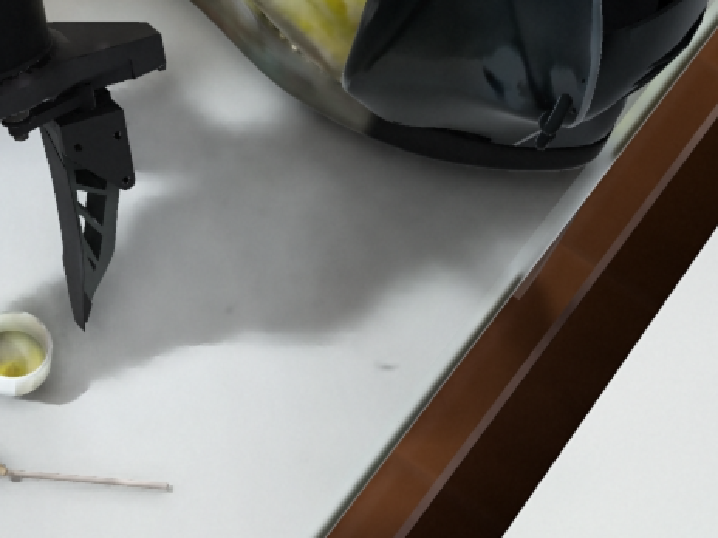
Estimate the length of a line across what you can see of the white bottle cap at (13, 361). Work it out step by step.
Actual span ≈ 3.4 cm
Opposite edges: (13, 310), (13, 395)
Apparent span = 395 − 310 = 85 px
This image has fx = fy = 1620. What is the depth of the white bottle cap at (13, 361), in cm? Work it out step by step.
Distance = focal length × actual span / apparent span = 1620 × 3.4 / 85 = 64.8 cm
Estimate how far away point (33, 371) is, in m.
0.658
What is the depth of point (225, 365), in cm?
67.3
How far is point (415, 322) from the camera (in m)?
0.693
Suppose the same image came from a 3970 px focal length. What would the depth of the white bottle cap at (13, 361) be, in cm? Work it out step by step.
Distance = focal length × actual span / apparent span = 3970 × 3.4 / 85 = 158.8 cm
